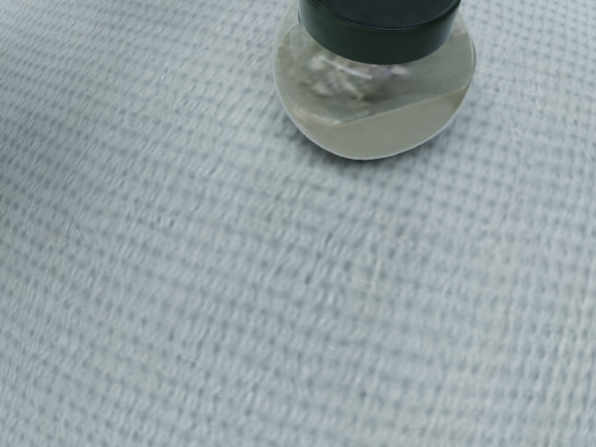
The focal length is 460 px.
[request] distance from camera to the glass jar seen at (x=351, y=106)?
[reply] 17.2 centimeters
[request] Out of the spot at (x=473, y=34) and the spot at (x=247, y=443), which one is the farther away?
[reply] the spot at (x=473, y=34)
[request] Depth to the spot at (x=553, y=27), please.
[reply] 25.6 centimeters
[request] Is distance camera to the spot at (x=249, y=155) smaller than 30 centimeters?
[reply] yes
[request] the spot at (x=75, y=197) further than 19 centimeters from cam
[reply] yes
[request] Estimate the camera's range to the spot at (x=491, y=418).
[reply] 19.0 centimeters
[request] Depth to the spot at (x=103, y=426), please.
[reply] 20.1 centimeters
